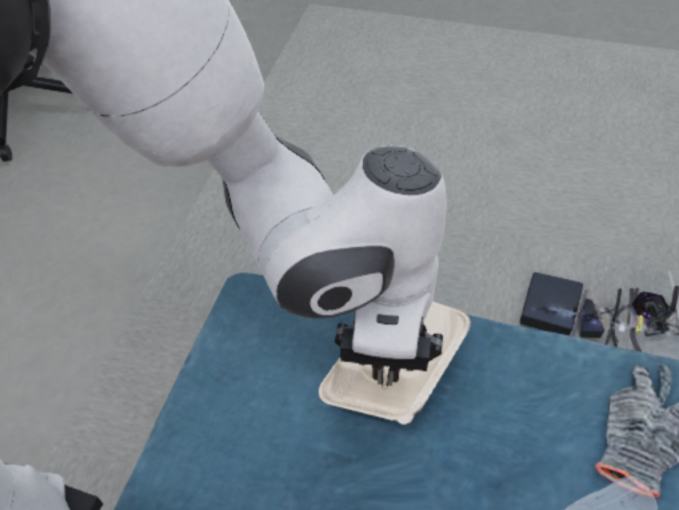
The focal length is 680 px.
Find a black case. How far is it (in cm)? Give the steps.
Position in the image: (548, 293)
Edges: (525, 297), (577, 310)
Span in the image = √((577 - 525)² + (310 - 297)²) = 54 px
Real span ≈ 13.7 cm
Depth = focal length × real span / span in the image = 680 × 13.7 / 54 = 172.5 cm
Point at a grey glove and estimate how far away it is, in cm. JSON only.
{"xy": [642, 429], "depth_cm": 82.8}
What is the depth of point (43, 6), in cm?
30.9
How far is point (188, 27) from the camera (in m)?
0.371
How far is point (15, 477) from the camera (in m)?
0.684
